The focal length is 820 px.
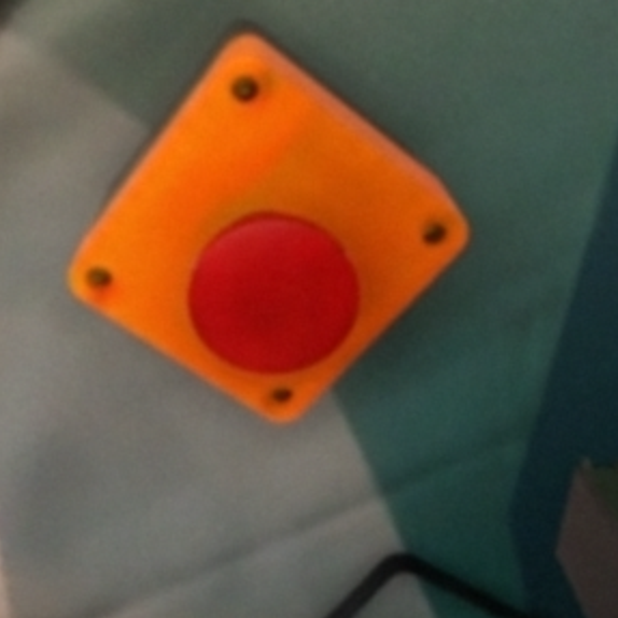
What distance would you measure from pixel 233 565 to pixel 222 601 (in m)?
0.02

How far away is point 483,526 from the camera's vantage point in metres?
0.34

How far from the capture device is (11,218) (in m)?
0.27

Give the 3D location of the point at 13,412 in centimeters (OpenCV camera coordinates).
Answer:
(-11.1, 3.9, 30.0)

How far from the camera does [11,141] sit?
253mm

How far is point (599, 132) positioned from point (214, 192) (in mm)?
137

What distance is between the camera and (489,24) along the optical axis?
0.820ft

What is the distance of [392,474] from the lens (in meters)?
0.33

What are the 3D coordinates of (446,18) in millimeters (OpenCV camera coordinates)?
(40, -87, 248)

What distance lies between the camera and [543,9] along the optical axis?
0.25m

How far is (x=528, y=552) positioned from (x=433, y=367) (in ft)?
0.34

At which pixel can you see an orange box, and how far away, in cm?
(246, 199), 20.2 cm

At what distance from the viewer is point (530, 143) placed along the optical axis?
26.9 centimetres

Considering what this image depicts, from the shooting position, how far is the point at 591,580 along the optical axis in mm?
126

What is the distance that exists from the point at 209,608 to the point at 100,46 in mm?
238
